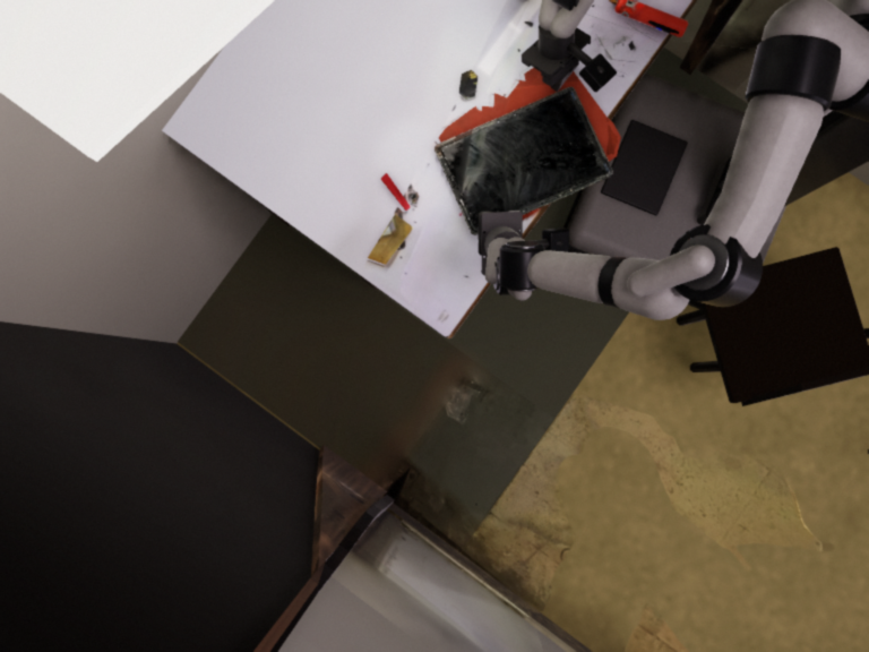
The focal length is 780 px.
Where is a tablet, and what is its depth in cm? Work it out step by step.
Position in the image: (551, 139)
Edge pixels: (452, 191), (594, 129)
Span in the image = sqrt((594 - 452)^2 + (191 - 129)^2) = 155 px
Actual span ≈ 26.6 cm
Distance from the camera = focal length * actual span / span in the image = 780 * 26.6 / 155 = 133.9 cm
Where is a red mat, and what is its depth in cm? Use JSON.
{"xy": [516, 100], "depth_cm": 136.0}
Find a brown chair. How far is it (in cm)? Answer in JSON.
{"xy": [753, 401], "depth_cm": 161.0}
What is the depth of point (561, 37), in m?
1.21
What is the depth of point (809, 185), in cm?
149.2
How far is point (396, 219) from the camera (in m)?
1.35
